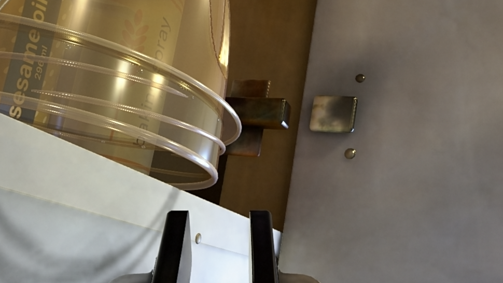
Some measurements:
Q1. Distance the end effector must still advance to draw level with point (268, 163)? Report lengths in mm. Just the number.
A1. 158

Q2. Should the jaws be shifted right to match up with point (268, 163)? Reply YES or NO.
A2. YES

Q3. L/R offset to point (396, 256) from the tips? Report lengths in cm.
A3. 9.1 to the right

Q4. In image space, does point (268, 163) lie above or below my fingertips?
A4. above

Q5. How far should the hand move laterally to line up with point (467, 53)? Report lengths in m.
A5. 0.134 to the right

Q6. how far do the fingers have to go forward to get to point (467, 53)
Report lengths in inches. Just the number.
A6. 6.2

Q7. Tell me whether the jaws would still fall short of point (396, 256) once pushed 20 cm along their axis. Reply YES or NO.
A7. NO

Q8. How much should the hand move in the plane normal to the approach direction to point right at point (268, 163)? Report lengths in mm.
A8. 24 to the right / 62 down

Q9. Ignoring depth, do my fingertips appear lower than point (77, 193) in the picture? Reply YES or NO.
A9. YES

